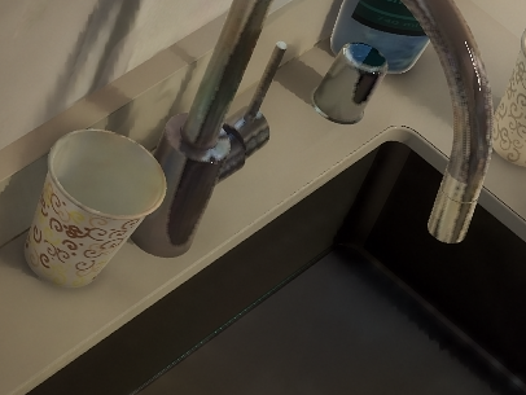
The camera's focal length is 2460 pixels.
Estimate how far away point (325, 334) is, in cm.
218.6
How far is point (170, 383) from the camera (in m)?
2.090
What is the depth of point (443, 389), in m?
2.185
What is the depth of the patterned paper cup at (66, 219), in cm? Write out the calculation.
Real span ≈ 13.1 cm
Edges: (27, 264), (135, 142)
Span in pixels = √((135 − 27)² + (264 − 142)²) = 163 px
Distance = focal length × real span / span in pixels = 2460 × 13.1 / 163 = 197.7 cm
